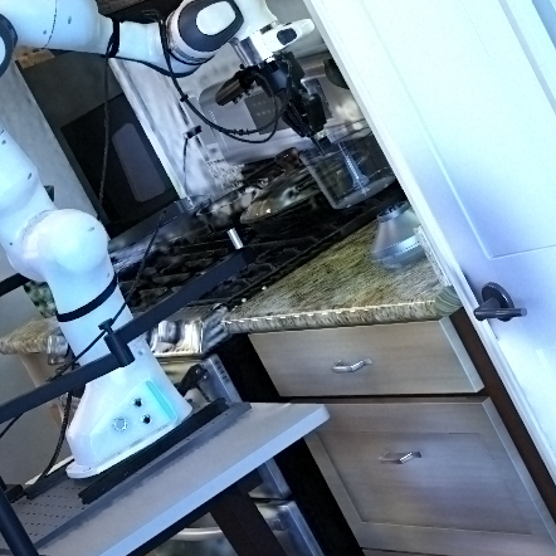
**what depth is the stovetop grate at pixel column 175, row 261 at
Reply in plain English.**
5.03 metres.

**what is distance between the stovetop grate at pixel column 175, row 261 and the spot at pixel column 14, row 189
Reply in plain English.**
Around 1.25 metres, point to point.

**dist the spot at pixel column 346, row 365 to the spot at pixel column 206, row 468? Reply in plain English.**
Close to 0.48 metres.

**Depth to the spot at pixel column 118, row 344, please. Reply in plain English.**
The depth is 3.36 metres.

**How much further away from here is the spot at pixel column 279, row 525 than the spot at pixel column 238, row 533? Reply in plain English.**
Looks like 0.63 metres.

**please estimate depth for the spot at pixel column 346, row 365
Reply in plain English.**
4.04 metres or so.

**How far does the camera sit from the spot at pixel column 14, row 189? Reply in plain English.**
The depth is 3.80 metres.

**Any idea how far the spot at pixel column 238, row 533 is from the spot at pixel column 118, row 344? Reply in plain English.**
Straight line: 0.53 metres.

